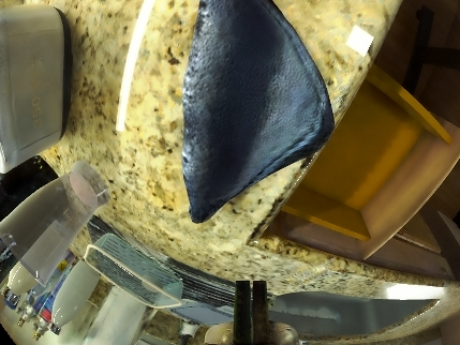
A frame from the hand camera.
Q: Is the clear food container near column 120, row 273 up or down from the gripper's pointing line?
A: down
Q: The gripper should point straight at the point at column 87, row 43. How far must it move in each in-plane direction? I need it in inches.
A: left by 7.6 inches, up by 7.4 inches
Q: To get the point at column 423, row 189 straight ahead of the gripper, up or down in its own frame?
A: down
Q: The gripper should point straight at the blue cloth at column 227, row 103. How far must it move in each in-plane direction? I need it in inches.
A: left by 0.7 inches, up by 3.8 inches
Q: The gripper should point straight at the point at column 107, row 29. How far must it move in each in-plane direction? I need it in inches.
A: left by 6.1 inches, up by 7.6 inches
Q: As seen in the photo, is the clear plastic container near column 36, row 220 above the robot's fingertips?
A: yes
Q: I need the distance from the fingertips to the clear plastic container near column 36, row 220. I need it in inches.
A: 10.1 inches
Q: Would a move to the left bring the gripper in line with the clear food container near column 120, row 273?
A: yes
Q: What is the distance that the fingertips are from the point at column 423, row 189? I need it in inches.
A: 14.4 inches
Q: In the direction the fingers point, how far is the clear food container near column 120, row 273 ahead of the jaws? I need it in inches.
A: 8.0 inches
